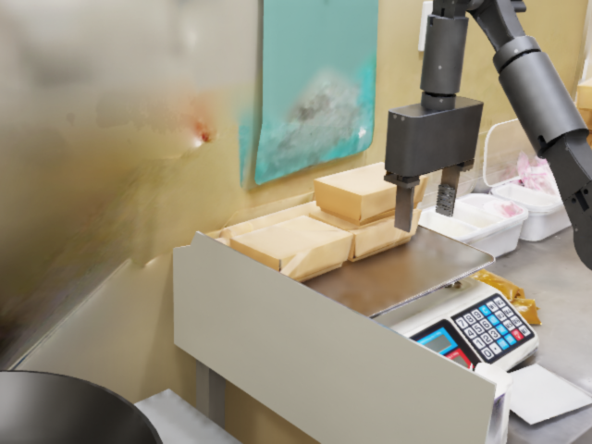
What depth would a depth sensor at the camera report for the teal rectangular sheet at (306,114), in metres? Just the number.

1.219

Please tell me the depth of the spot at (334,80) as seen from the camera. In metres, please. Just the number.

1.240

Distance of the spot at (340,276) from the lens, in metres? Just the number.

1.116

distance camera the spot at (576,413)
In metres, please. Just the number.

1.024

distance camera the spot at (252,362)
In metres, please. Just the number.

1.057

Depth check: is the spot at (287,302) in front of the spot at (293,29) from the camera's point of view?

Yes

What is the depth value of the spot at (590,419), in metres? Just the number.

1.013

